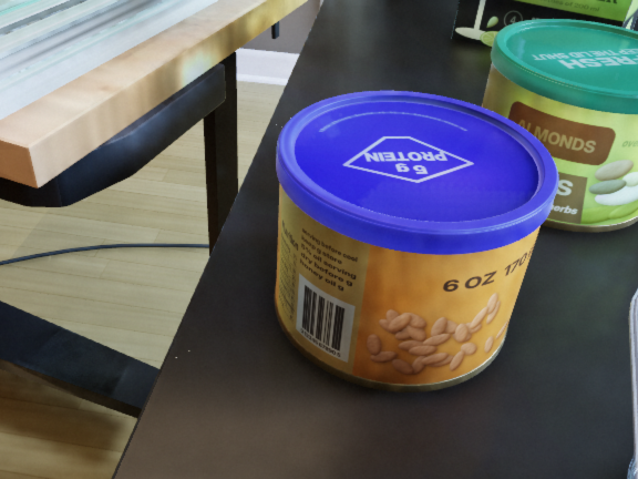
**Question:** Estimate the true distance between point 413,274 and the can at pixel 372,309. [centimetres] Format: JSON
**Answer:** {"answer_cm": 1.8}

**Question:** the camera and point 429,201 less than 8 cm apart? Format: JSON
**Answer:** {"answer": false}

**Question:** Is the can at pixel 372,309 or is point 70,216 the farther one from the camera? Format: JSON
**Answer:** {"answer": "point 70,216"}

